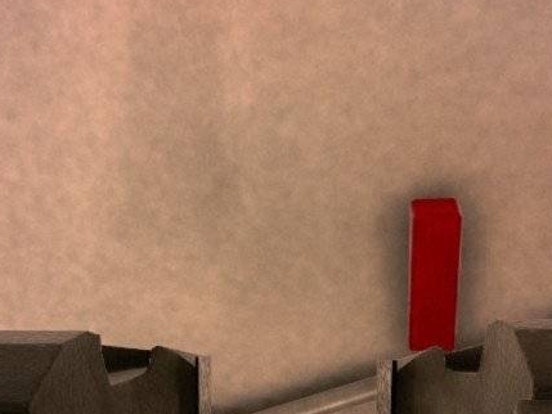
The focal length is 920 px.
Is distance camera to the surface at 31,26 smaller than 0.33 metres?
(A) Yes
(B) No
Answer: A
How far away from the viewer does the rod near 346,395 sit?
(A) 0.117 metres
(B) 0.238 metres
Answer: B
What depth does the camera see the surface at 95,144 at?
(A) 0.224 metres
(B) 0.329 metres
Answer: A
How far away from the viewer does the surface at 461,66 sit?
(A) 0.212 metres
(B) 0.339 metres
Answer: A
Quick check: how far is the surface at 31,26 from the surface at 461,66?
(A) 0.208 metres
(B) 0.100 metres
(C) 0.435 metres
Answer: B
Not the pixel distance, the real one: how far is the rod near 346,395 from the surface at 355,125?
(A) 0.119 metres
(B) 0.026 metres
(C) 0.043 metres
(D) 0.072 metres
Answer: D
